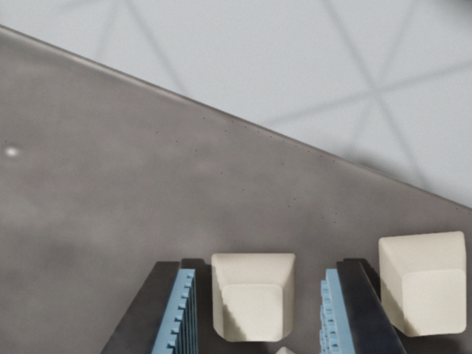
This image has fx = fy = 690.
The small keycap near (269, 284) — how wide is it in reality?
1.8 cm

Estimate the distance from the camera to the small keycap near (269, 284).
14.0 cm

